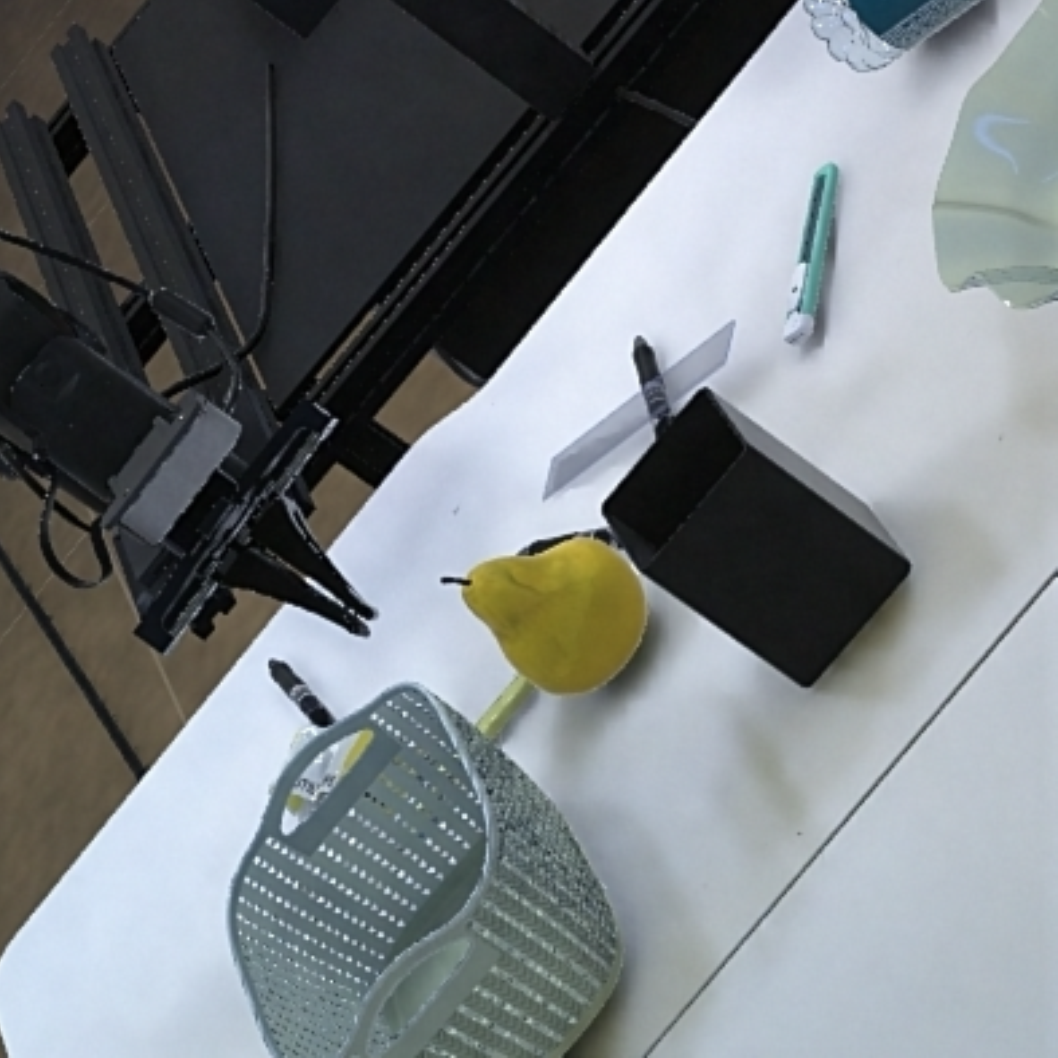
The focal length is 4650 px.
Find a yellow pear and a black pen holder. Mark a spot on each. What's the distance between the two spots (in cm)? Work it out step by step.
Yellow pear: pixel (570, 586), depth ≈ 219.5 cm
Black pen holder: pixel (712, 465), depth ≈ 210.0 cm
Difference in the image plane ≈ 8.0 cm
Depth difference = 219.5 − 210.0 = 9.5 cm
Straight-line distance = √(difference in the image plane² + depth difference²) = √(8.0² + 9.5²) = 12.4 cm
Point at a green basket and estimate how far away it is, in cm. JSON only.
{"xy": [527, 922], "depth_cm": 202.7}
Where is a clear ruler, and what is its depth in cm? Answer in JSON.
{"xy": [667, 388], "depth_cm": 230.7}
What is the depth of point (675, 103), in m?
2.898
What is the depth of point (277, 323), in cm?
281.6
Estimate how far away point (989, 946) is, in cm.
185.2
